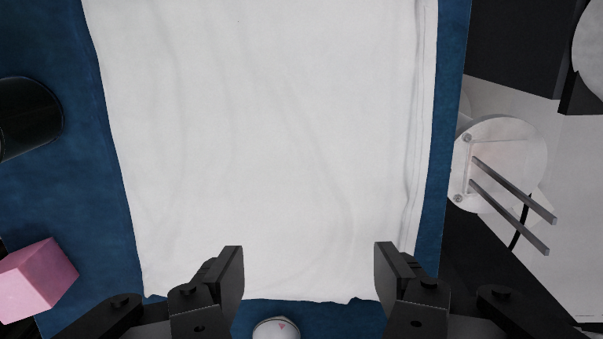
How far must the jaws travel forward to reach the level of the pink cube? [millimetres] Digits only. 256
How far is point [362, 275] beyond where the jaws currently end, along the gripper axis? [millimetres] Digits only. 321
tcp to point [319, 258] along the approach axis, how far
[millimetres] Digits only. 316
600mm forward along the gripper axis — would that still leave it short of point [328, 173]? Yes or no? no
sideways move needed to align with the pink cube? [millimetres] left by 342
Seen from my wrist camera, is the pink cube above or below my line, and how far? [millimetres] down by 122
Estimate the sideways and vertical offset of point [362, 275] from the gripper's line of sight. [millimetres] right by 76, down by 156
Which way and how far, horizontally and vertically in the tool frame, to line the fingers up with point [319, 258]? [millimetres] right by 17, down by 129
